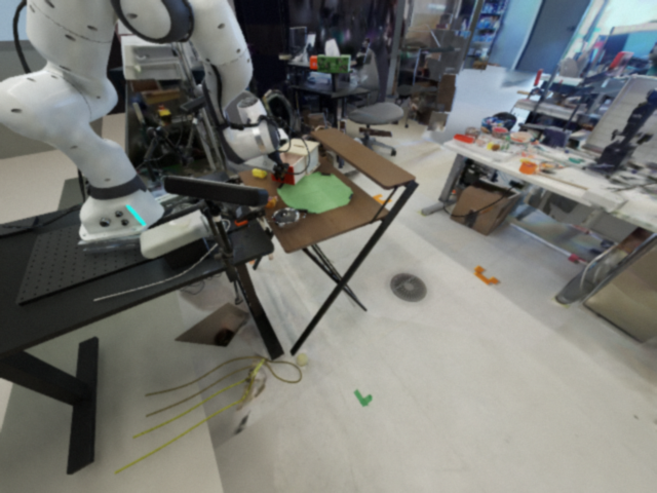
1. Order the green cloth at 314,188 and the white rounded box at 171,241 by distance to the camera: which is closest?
It's the white rounded box.
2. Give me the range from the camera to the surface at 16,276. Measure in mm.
687 millimeters from the camera.
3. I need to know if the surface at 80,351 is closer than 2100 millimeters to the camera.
yes
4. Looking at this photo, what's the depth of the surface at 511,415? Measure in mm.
1094 millimeters or so.
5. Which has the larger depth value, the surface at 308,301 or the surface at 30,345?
That's the surface at 308,301.
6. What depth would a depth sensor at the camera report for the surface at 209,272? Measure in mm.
The surface at 209,272 sits about 706 millimeters away.
